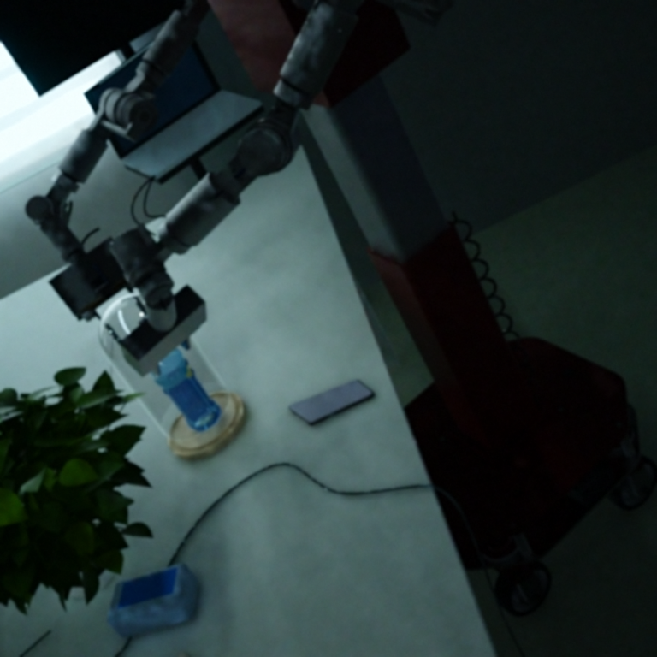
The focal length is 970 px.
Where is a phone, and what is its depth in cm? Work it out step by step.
Position in the image: (307, 407)
Edge pixels: (297, 416), (370, 388)
Span in pixels = sqrt((370 - 297)^2 + (416 - 388)^2) = 78 px
Physical span: about 14.2 cm
Depth = focal length * physical span / span in pixels = 970 * 14.2 / 78 = 176.6 cm
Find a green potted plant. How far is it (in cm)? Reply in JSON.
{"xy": [32, 501], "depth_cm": 143.7}
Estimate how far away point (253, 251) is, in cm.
231.4
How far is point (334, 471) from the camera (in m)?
1.614
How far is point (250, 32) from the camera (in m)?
1.601
